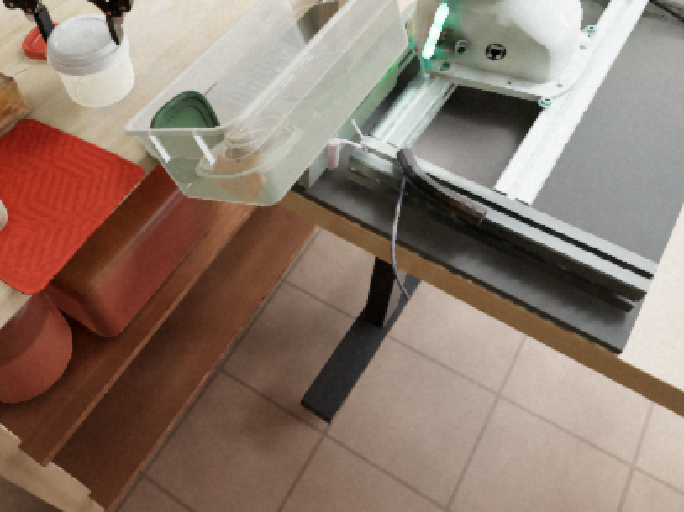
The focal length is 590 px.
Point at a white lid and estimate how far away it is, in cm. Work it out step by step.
Pixel: (76, 37)
Edge pixels: (47, 44), (127, 44)
Apparent span = 127 - 47 = 80 px
Actual span: about 8.8 cm
Depth = focal length * actual span / apparent span = 590 * 8.8 / 80 = 64.9 cm
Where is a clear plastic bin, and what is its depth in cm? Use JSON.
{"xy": [276, 111], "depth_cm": 57.5}
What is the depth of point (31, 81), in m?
0.759
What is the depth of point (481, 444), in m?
1.335
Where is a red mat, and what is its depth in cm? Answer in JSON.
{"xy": [59, 214], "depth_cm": 62.7}
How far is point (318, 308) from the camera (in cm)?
155.6
